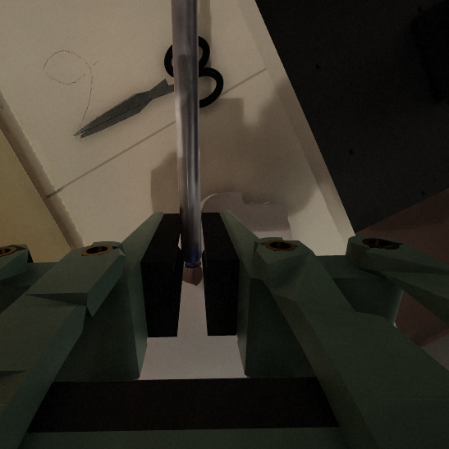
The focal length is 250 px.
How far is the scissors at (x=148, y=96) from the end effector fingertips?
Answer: Approx. 12.5 cm
